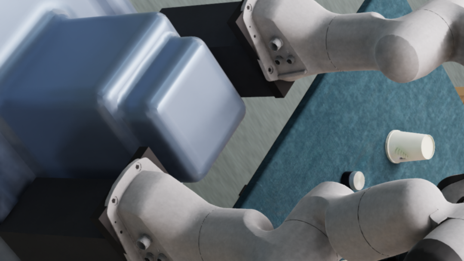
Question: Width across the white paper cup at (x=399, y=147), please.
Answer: 0.06m

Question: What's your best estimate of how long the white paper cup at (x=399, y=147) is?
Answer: 0.10m

